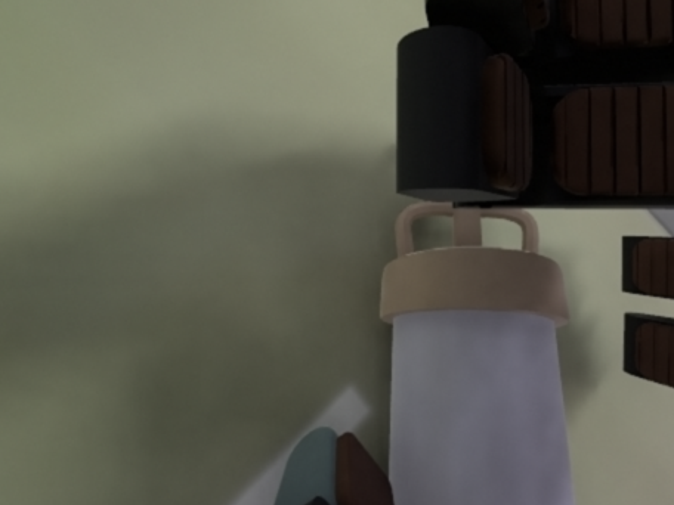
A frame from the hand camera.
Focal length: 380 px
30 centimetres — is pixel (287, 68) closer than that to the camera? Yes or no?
yes
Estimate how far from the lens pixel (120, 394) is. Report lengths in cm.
11.5 centimetres
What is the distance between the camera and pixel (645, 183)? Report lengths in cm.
5.3 centimetres
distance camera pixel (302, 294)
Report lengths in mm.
133 millimetres
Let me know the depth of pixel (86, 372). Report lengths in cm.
11.5 centimetres
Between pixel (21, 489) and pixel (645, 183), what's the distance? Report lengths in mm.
146 millimetres
